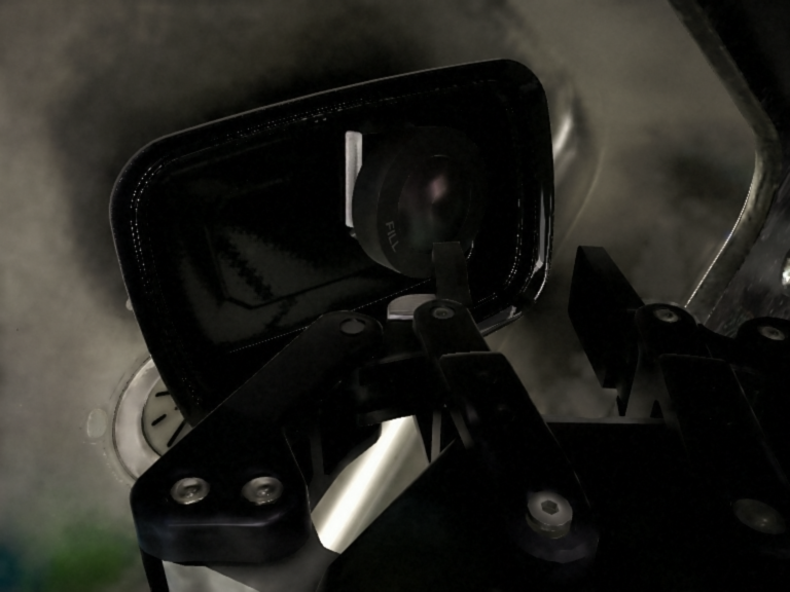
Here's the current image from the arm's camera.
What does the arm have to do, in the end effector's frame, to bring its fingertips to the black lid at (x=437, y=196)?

Move the gripper 1.3 cm to the left, 3.3 cm down and 16.3 cm forward.

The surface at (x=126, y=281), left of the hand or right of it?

Confirmed: left.

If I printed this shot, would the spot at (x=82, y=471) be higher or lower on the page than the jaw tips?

In the shot, the spot at (x=82, y=471) appears lower than the jaw tips.

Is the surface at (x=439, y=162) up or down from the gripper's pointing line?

For pointing at the surface at (x=439, y=162), the required vertical shift in the gripper's frame is down.

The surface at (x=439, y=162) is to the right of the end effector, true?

Nope

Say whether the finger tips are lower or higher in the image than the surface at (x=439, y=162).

The finger tips are lower in the image.

